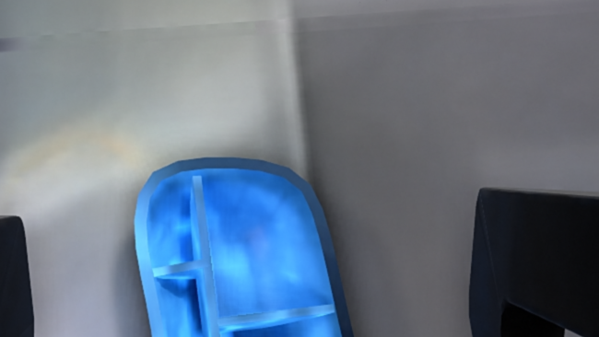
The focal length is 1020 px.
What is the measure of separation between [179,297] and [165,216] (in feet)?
0.035

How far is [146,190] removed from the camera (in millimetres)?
126

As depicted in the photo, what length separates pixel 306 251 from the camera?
129mm

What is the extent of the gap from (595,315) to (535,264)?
0.013m

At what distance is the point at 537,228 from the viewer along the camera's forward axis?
80 millimetres

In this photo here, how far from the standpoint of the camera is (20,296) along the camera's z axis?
10.2cm

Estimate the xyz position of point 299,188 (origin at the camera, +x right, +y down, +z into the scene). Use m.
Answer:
(0.000, 0.002, 0.128)

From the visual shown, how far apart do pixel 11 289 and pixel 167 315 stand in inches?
1.21

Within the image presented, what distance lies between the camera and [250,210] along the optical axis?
0.134 m

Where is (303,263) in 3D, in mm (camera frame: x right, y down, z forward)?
(1, 12, 130)

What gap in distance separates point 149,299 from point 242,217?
1.8 centimetres

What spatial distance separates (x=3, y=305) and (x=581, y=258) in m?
0.054

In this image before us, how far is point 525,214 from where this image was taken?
0.273 ft

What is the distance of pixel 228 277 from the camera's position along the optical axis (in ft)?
0.443

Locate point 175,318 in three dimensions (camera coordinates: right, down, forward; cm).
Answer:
(-1.6, 1.9, 12.8)

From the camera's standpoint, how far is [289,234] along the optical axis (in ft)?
0.433

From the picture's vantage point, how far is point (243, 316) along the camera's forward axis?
124 mm
